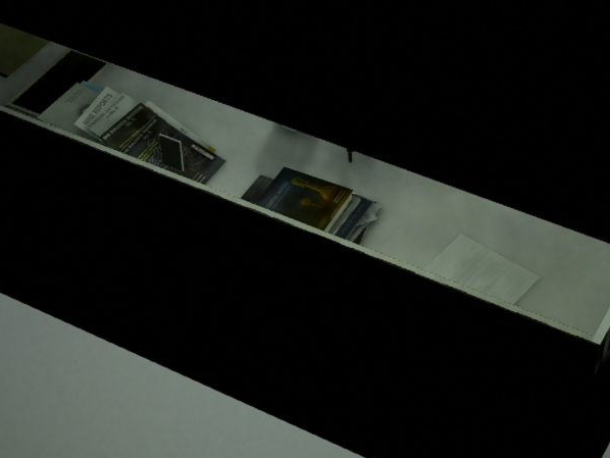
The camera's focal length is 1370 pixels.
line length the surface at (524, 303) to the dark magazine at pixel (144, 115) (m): 1.36
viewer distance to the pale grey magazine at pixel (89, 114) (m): 4.37
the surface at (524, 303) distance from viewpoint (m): 3.91
